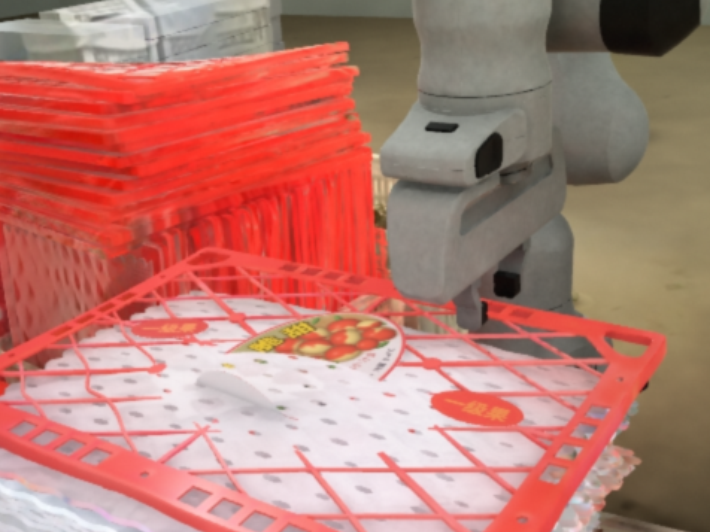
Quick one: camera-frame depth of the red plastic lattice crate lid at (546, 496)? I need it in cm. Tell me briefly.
Depth: 45.5 centimetres.
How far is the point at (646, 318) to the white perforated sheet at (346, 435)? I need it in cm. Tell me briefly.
Roughly 124.2 centimetres in a straight line.
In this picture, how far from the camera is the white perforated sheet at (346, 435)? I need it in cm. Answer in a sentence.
The depth is 52.0 centimetres.
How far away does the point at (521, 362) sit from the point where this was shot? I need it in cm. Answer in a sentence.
It's roughly 58.3 centimetres from the lens.
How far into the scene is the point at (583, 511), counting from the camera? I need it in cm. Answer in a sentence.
Its depth is about 51.6 centimetres.
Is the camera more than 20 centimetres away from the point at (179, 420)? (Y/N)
Y
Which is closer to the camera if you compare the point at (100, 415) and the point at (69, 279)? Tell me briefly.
The point at (100, 415).
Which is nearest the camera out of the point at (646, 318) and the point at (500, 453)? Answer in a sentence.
The point at (500, 453) is nearer the lens.
